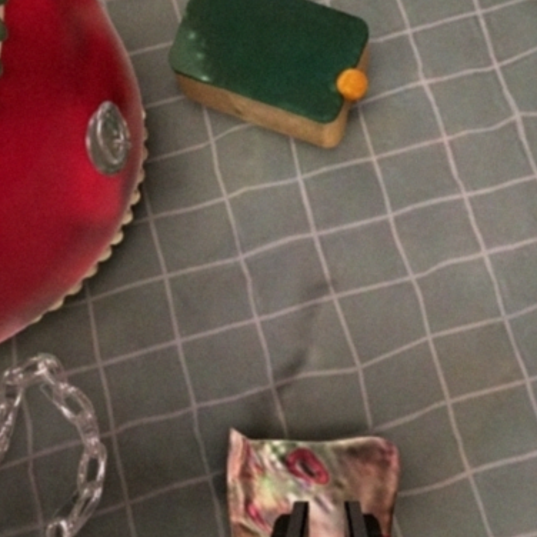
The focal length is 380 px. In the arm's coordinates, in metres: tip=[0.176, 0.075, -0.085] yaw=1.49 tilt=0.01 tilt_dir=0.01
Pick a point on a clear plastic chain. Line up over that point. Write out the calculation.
Clear plastic chain: pixel (16, 380)
Going straight down, the gripper lands at: (326, 514)
Error right in the image ≈ -0.173 m
Error up in the image ≈ 0.055 m
Image right, in the arm's axes = (cos(yaw), sin(yaw)) = (cos(1.49), sin(1.49)) = (0.081, 0.997)
Image up, in the arm's axes = (-sin(yaw), cos(yaw)) = (-0.997, 0.081)
Move = error right · image right + error up · image up = -0.173 · (0.081, 0.997) + 0.055 · (-0.997, 0.081) = (-0.069, -0.168) m
Target = tip + move = (0.176, 0.075) + (-0.069, -0.168) = (0.107, -0.093) m
Distance to move = √((-0.069)² + (-0.168)²) = 0.182 m
Lined up to begin with (within 0.02 m)? 0.182 ≥ 0.02, so no
